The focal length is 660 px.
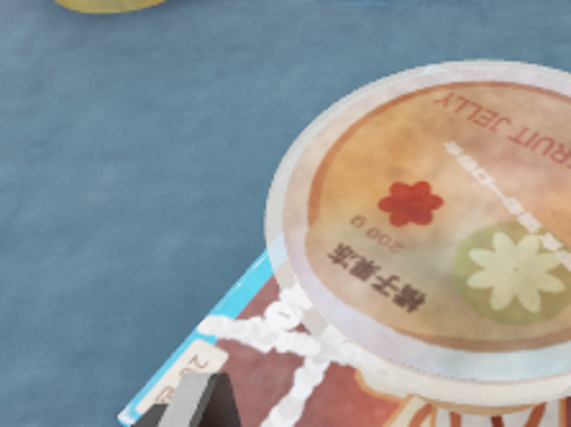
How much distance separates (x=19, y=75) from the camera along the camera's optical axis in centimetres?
37.9

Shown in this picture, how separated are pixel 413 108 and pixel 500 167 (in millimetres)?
28

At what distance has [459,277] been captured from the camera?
0.12m

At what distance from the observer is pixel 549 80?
0.15 meters

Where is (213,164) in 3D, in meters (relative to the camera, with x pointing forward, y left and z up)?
(0.309, 0.028, 0.022)

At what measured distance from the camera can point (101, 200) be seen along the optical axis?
306mm

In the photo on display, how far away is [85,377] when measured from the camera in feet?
0.82

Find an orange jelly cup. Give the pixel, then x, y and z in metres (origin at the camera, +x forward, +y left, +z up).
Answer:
(554,208), at (0.124, -0.054, 0.001)

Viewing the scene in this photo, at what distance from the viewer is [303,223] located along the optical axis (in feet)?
0.44

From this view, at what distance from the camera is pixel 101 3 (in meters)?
0.40

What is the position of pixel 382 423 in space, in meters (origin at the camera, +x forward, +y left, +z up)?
(0.161, -0.025, -0.051)

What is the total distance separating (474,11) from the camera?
355 mm

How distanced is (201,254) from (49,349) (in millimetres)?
59
